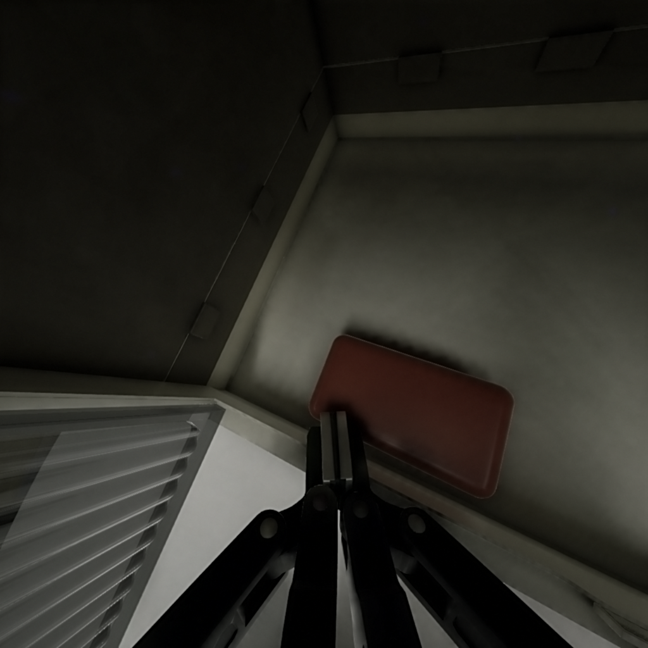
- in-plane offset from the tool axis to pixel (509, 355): 113 mm to the right; 19 mm up
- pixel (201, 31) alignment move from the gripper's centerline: 63 mm to the left; 176 mm up
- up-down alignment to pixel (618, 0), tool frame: 201 mm up
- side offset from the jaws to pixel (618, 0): 151 mm to the right
